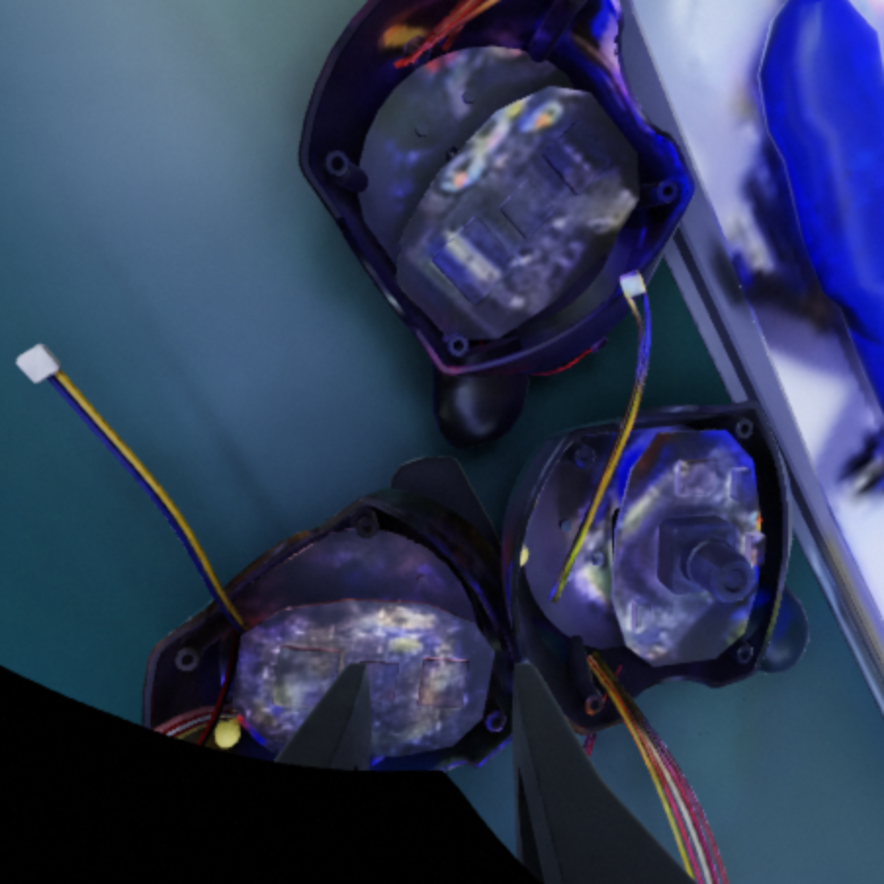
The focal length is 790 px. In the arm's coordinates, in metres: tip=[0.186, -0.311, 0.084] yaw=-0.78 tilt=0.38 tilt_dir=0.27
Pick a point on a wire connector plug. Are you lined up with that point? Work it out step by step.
Wire connector plug: at (44, 358)
Spot straight below the gripper: (390, 535)
Offset right in the image ~ -0.063 m
Offset up in the image ~ 0.052 m
Image right, in the arm's axes = (cos(yaw), sin(yaw)) = (cos(-0.78), sin(-0.78)) = (0.711, -0.703)
Image up, in the arm's axes = (-sin(yaw), cos(yaw)) = (0.703, 0.711)
Move = offset right * image right + offset up * image up = -0.063 * (0.711, -0.703) + 0.052 * (0.703, 0.711) = (-0.008, 0.081) m
New position = tip + move = (0.186, -0.311) + (-0.008, 0.081) = (0.178, -0.230) m
Distance to move = sqrt((-0.008)**2 + 0.081**2) = 0.081 m
Lined up (within 0.02 m)? 0.081 >= 0.02, so no
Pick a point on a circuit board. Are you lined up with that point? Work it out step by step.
Circuit board: at (525, 204)
Spot straight below the gripper: (390, 535)
Offset right in the image ~ 0.032 m
Offset up in the image ~ 0.083 m
Image right, in the arm's axes = (cos(yaw), sin(yaw)) = (cos(-0.78), sin(-0.78)) = (0.711, -0.703)
Image up, in the arm's axes = (-sin(yaw), cos(yaw)) = (0.703, 0.711)
Move = offset right * image right + offset up * image up = 0.032 * (0.711, -0.703) + 0.083 * (0.703, 0.711) = (0.081, 0.037) m
New position = tip + move = (0.186, -0.311) + (0.081, 0.037) = (0.267, -0.274) m
Distance to move = sqrt(0.081**2 + 0.037**2) = 0.089 m
Lined up (within 0.02 m)? 0.089 >= 0.02, so no
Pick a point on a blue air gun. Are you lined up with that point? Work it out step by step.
Blue air gun: at (861, 157)
Spot straight below the gripper: (390, 535)
Offset right in the image ~ 0.117 m
Offset up in the image ~ 0.096 m
Image right, in the arm's axes = (cos(yaw), sin(yaw)) = (cos(-0.78), sin(-0.78)) = (0.711, -0.703)
Image up, in the arm's axes = (-sin(yaw), cos(yaw)) = (0.703, 0.711)
Move = offset right * image right + offset up * image up = 0.117 * (0.711, -0.703) + 0.096 * (0.703, 0.711) = (0.151, -0.014) m
New position = tip + move = (0.186, -0.311) + (0.151, -0.014) = (0.337, -0.325) m
Distance to move = sqrt(0.151**2 + (-0.014)**2) = 0.152 m
Lined up (within 0.02 m)? 0.152 >= 0.02, so no
